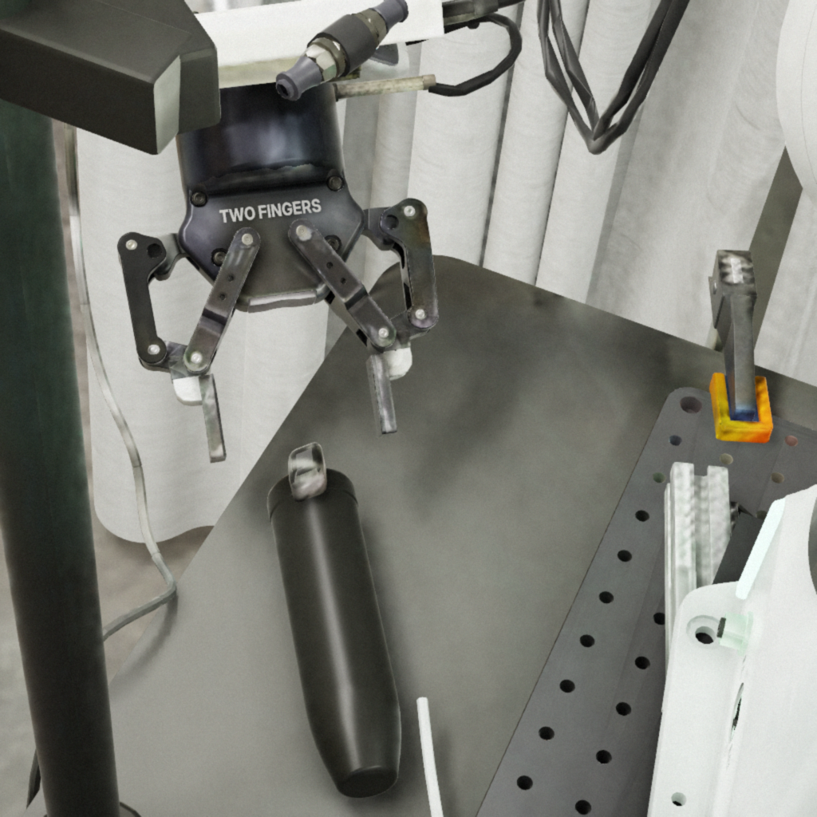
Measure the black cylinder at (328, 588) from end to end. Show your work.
Physical size: about 15.5 cm
Opposite edges: (300, 447), (370, 797)
Size in pixels = sqrt((370 - 300)^2 + (797 - 447)^2) = 357 px
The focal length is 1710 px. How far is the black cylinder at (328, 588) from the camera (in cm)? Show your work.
Depth = focal length * physical size / size in pixels = 1710 * 15.5 / 357 = 74.2 cm
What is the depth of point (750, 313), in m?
0.836
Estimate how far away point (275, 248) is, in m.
0.764
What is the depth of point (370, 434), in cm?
83.2
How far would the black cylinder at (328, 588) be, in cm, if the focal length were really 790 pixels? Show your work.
Depth = focal length * physical size / size in pixels = 790 * 15.5 / 357 = 34.3 cm
